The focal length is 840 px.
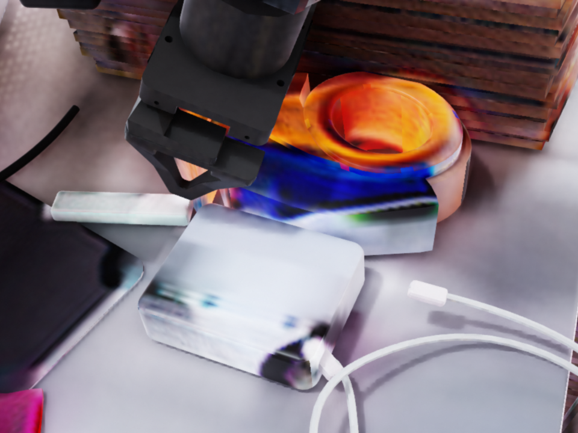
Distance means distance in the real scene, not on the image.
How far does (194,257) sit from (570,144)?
0.25 meters

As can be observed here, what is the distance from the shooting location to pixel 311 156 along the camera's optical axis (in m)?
0.46

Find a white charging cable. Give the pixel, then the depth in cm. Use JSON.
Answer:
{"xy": [330, 366], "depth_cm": 40.4}

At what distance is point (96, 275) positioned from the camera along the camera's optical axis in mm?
471

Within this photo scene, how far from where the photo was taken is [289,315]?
1.351ft

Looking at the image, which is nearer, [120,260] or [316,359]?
[316,359]

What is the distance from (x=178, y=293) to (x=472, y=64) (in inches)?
8.05

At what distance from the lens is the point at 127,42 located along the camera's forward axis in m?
0.55

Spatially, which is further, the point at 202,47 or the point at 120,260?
the point at 120,260

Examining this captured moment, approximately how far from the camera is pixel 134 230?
49.5 cm

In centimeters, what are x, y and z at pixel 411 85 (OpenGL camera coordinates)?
(7.2, 7.7, -48.6)

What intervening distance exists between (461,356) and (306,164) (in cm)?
13.1

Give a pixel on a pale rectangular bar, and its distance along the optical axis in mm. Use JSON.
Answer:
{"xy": [99, 205], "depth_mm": 495}

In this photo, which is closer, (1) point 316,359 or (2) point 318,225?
(1) point 316,359

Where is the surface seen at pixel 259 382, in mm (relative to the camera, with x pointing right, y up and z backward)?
(-15, -84, -420)

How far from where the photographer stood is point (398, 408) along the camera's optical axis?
404 millimetres

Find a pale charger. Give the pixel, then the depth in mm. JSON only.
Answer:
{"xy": [251, 285], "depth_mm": 426}

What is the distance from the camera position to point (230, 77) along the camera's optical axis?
400 mm

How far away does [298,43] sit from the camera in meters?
0.42

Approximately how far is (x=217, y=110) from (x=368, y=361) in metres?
0.14
